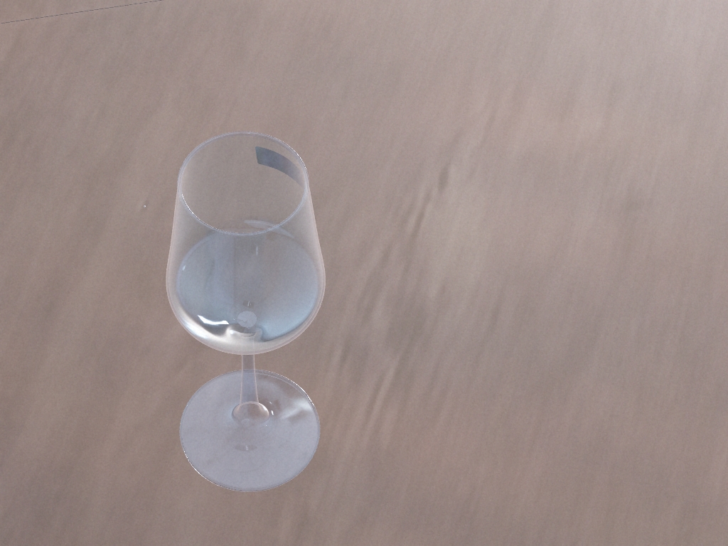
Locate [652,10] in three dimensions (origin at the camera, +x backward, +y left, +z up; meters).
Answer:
(-1.265, -0.182, 0.166)

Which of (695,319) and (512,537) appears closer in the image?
(512,537)

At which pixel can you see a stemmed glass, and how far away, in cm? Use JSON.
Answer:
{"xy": [233, 252], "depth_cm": 89.1}

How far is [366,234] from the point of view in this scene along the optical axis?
115.9 cm

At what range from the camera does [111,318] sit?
112.0 centimetres

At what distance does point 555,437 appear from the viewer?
1087mm

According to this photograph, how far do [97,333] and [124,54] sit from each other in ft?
0.667

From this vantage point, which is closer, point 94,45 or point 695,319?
point 695,319

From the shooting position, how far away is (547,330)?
3.693ft

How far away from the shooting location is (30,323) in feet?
3.663

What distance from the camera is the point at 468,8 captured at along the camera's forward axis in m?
1.261

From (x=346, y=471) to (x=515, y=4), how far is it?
1.157 ft

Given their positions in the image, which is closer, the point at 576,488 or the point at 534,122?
the point at 576,488

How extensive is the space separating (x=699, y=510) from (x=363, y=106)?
32.5 cm

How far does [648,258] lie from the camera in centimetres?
115.6

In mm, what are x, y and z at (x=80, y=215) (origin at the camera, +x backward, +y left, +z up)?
(-1160, 164, 34)

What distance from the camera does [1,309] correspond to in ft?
3.678

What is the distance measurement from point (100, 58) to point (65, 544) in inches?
13.01
